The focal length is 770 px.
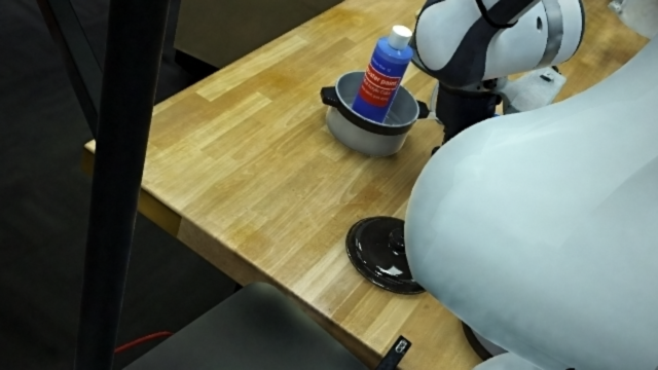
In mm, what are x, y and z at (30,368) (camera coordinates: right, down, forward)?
(-590, 362, 1529)

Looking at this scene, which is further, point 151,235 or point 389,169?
point 151,235

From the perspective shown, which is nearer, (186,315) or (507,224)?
(507,224)

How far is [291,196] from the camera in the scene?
972 mm

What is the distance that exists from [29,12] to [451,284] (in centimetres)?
232.2

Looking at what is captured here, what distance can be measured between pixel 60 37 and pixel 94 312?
0.185 m

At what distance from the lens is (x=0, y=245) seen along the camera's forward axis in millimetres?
1722

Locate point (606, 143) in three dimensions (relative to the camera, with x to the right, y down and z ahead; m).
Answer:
(0.120, -0.018, 0.335)

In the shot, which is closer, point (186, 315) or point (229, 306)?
point (229, 306)

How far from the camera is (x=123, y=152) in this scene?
42.1 centimetres

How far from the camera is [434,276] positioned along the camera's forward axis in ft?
1.187

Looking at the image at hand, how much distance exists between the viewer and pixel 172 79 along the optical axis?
2349mm

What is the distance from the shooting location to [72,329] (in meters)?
1.621

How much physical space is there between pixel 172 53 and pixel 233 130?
149.8 centimetres

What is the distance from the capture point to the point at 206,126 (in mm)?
1023

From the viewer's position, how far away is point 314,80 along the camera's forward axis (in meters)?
1.179

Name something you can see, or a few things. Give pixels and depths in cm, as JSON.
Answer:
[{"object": "grey pot", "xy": [368, 140], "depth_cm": 105.9}, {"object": "blue bottle", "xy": [367, 100], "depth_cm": 106.9}]

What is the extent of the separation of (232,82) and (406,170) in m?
0.279
